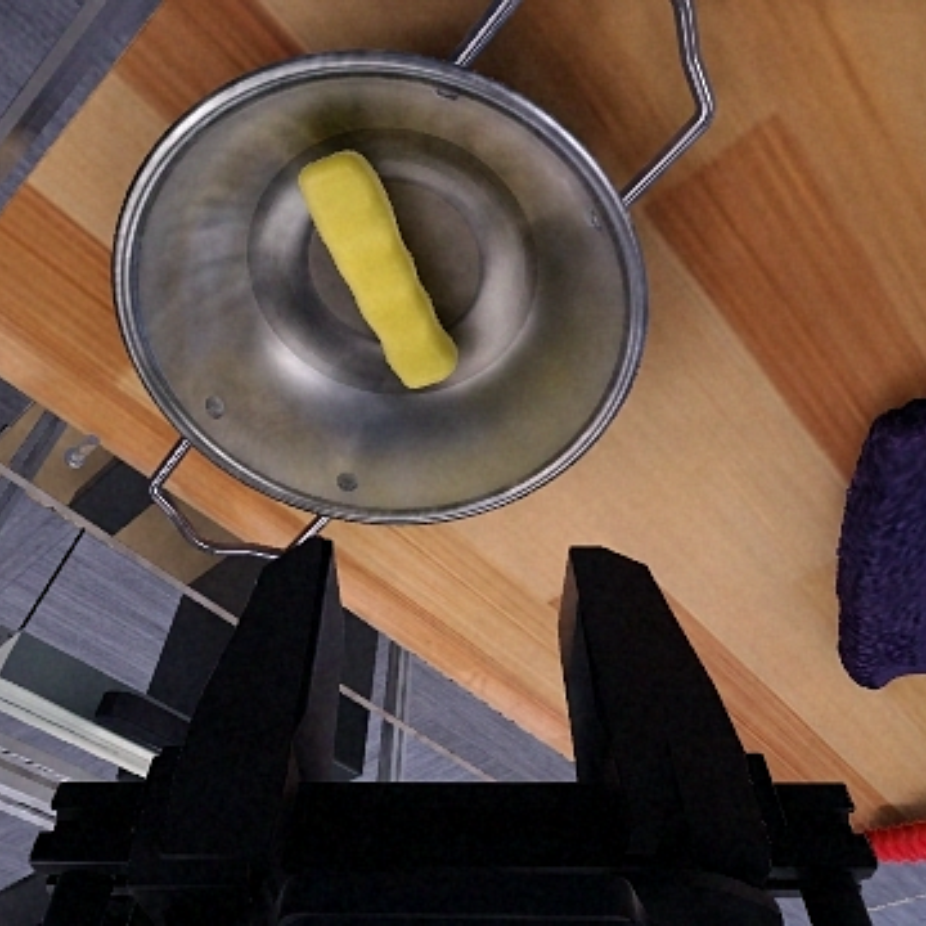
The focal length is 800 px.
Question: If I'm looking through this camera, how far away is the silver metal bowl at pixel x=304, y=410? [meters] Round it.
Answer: approx. 0.19 meters

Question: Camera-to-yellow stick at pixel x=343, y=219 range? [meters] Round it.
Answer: approx. 0.15 meters

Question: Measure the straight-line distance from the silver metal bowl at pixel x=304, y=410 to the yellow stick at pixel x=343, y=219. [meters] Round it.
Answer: approx. 0.05 meters

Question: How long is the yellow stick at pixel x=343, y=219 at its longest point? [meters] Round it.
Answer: approx. 0.05 meters

